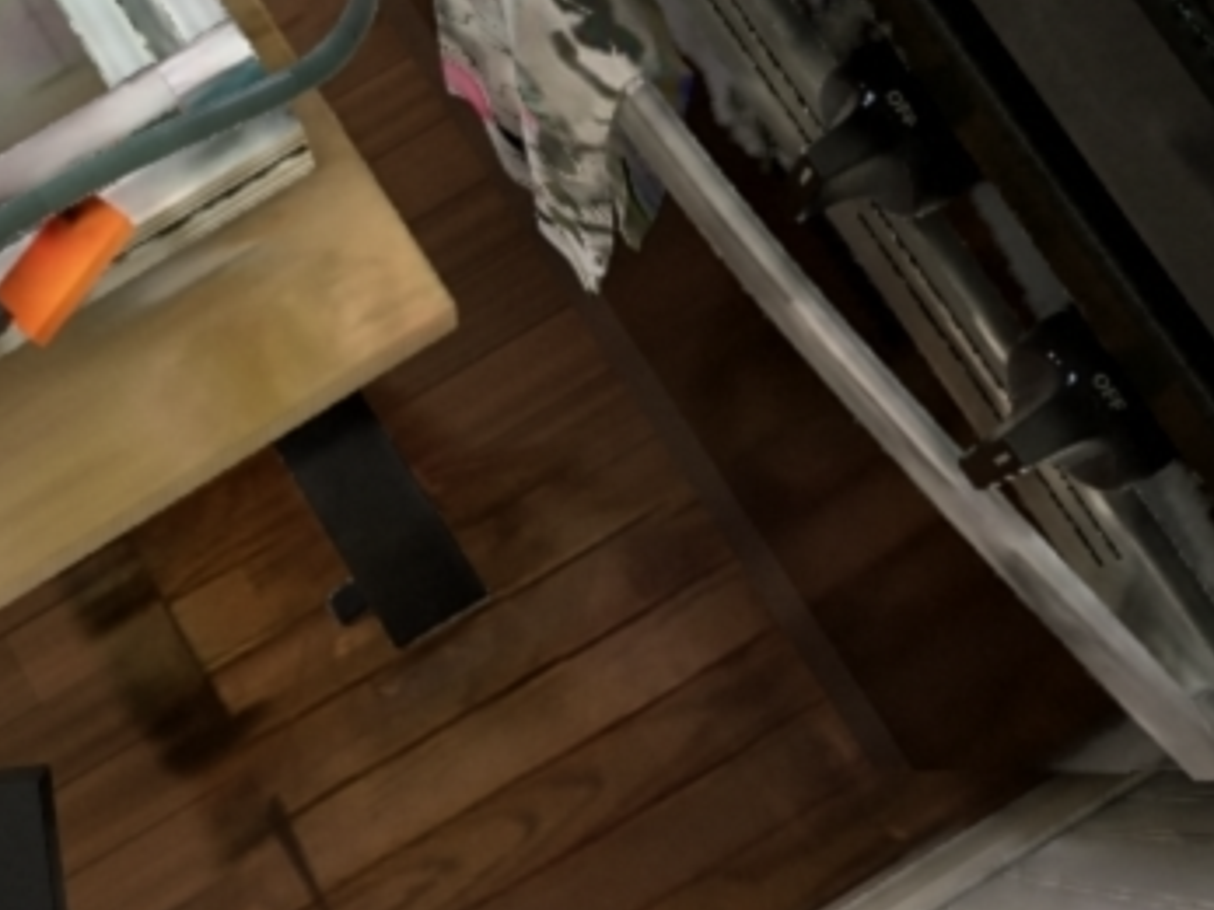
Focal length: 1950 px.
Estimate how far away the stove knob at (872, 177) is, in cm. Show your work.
Real span ≈ 4.4 cm
Endpoints: (819, 100), (902, 220)
Span in the image = √((902 - 819)² + (220 - 100)²) = 146 px
Distance = focal length · real span / span in the image = 1950 · 4.4 / 146 = 58.8 cm
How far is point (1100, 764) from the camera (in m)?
0.77
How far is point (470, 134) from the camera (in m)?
1.37
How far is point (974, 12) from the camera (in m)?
0.50
